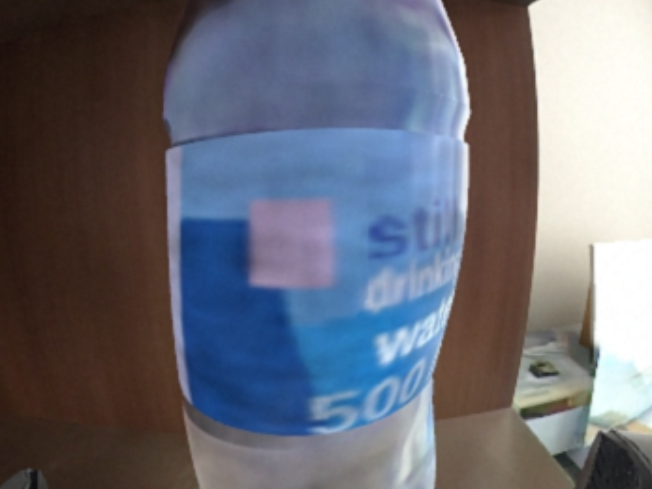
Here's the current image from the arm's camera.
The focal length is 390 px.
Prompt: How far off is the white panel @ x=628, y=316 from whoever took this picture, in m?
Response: Maybe 1.016m.

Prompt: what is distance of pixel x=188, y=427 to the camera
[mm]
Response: 64mm or so.

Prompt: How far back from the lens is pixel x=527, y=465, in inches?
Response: 6.9in from the camera.

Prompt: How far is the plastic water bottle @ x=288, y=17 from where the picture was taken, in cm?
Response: Roughly 4.4cm from the viewpoint.

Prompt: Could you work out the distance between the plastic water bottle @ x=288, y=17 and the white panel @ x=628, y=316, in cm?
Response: I'd say 142.1cm.

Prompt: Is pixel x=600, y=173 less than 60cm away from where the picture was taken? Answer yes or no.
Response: No

